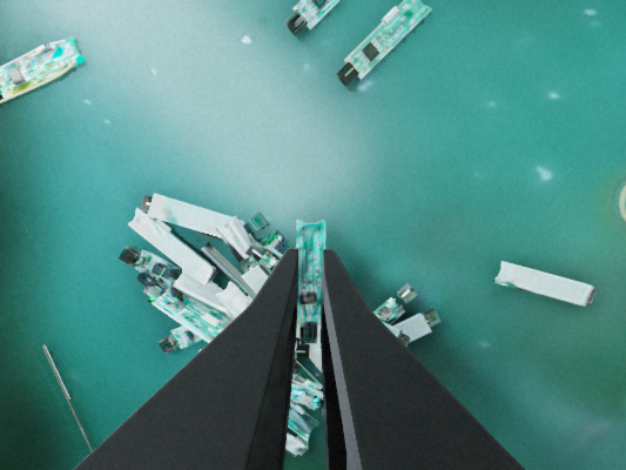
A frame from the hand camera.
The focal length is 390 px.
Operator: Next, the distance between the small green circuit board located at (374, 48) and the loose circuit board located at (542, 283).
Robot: 0.103 m.
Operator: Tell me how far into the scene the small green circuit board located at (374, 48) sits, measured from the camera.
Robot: 0.130 m.
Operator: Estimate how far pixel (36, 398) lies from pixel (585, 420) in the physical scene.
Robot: 0.223 m.
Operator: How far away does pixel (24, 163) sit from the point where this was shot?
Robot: 0.138 m.
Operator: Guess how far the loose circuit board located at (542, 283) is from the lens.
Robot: 0.147 m.
